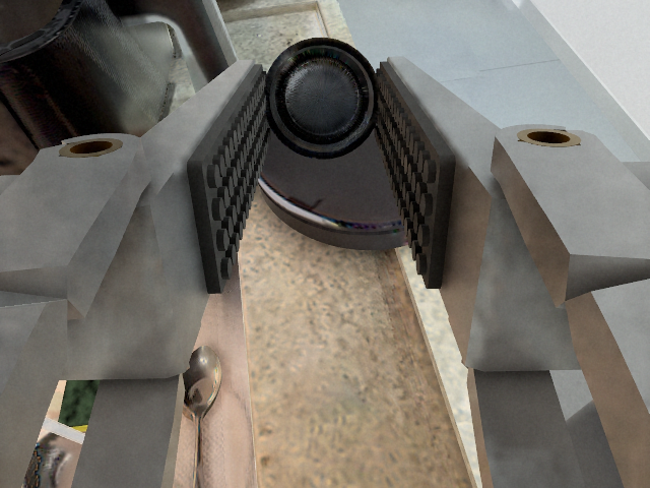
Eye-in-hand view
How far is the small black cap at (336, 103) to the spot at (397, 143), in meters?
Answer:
0.049m
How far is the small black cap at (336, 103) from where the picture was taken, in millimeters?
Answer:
133mm
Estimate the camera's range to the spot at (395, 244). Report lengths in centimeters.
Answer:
31.9cm
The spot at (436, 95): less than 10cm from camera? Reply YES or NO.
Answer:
YES
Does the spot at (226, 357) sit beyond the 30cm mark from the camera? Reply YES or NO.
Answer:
YES
